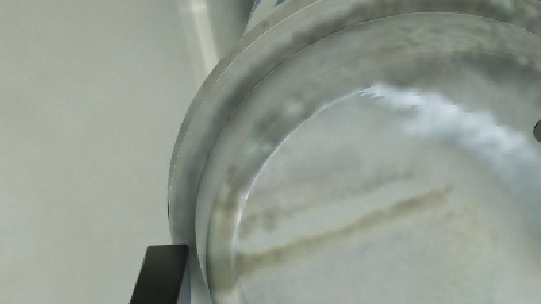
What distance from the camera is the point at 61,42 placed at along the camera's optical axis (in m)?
0.27

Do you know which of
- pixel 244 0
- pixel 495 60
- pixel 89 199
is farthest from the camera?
pixel 89 199

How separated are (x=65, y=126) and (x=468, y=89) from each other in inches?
6.81

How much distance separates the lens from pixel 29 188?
296 mm

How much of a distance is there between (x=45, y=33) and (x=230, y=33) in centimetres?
5.6

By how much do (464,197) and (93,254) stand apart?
0.598ft

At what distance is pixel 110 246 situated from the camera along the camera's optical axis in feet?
1.01

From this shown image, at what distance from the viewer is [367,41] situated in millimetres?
146

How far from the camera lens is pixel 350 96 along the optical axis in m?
0.15

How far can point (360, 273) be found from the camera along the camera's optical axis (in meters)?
0.16

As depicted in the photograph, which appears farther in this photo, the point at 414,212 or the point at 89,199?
the point at 89,199

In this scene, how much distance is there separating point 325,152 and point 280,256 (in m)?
0.02

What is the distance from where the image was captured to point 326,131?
150 millimetres

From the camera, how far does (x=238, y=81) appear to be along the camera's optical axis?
15.4 cm

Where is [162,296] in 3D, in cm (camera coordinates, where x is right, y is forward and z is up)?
(-1.6, 13.3, -2.2)

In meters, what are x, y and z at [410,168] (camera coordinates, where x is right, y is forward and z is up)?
(0.025, 0.154, -0.003)

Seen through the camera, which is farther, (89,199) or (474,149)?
(89,199)

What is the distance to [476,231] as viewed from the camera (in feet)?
0.52

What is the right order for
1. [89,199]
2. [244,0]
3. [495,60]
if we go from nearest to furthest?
[495,60] < [244,0] < [89,199]

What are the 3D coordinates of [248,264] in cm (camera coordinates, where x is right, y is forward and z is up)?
(-0.4, 16.1, -2.0)

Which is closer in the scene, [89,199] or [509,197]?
[509,197]

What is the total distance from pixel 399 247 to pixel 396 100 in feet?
0.10
